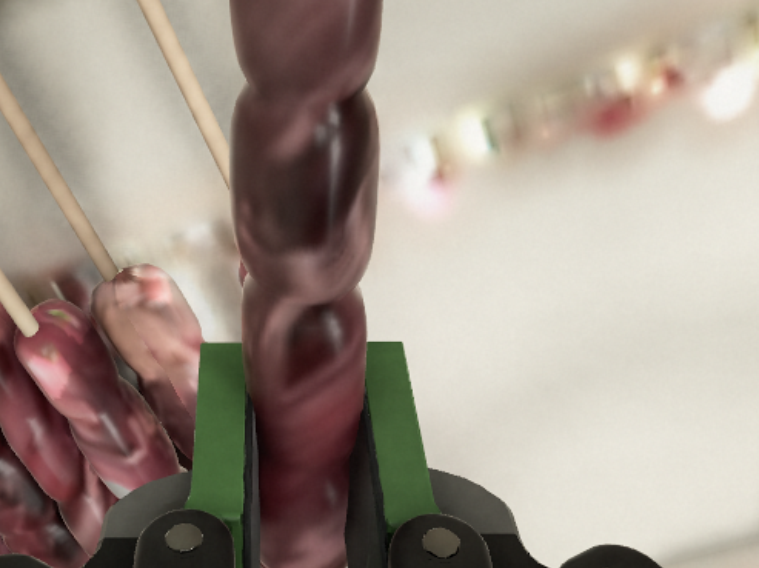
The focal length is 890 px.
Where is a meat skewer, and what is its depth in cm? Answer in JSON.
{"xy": [305, 291], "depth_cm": 11.4}
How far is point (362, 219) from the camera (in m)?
0.112
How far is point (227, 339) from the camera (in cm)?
23.2
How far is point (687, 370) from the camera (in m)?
0.240
